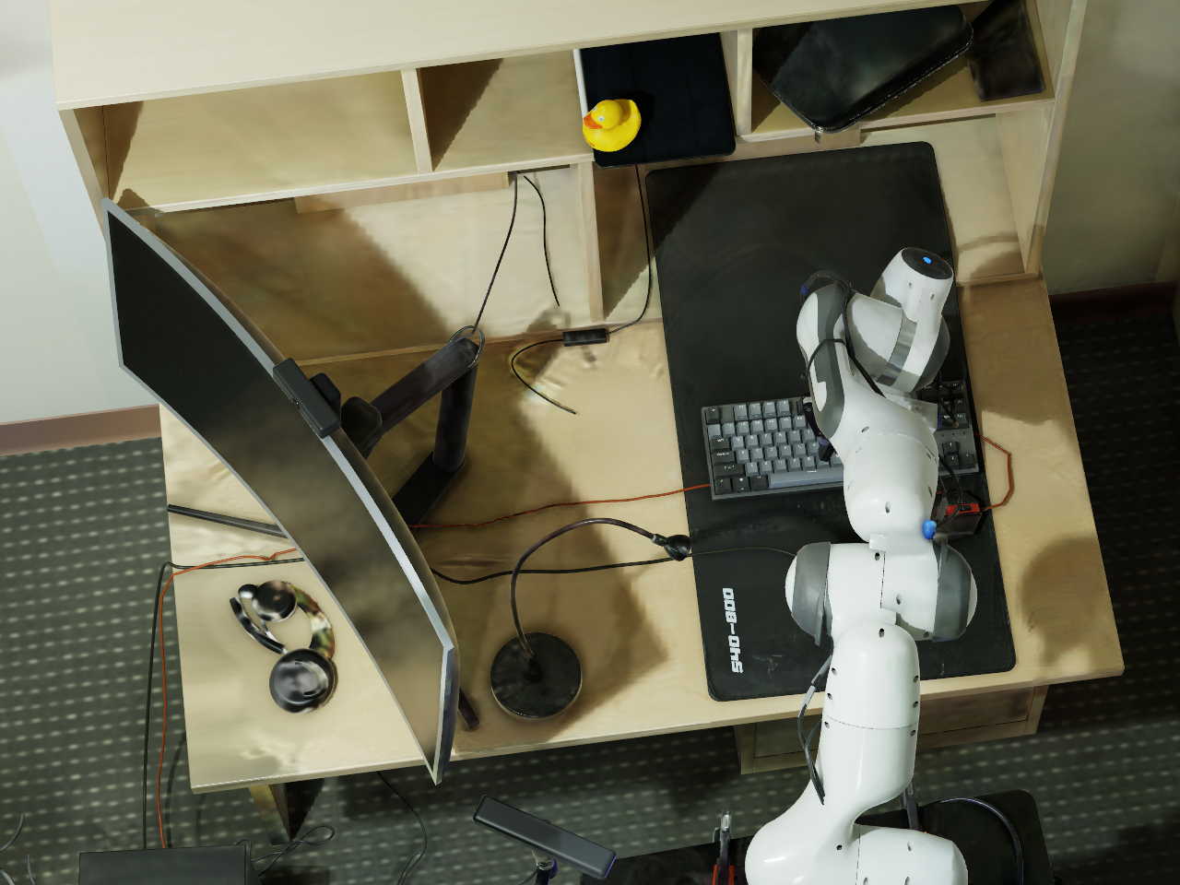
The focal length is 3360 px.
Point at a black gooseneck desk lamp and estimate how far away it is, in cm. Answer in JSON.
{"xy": [538, 659], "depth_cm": 439.1}
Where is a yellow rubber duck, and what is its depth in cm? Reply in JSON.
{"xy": [601, 127], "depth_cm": 410.7}
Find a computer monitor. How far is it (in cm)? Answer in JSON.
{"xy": [150, 298], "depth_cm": 418.7}
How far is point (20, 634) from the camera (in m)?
5.267
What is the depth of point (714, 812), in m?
5.110
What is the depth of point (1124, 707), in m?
5.157
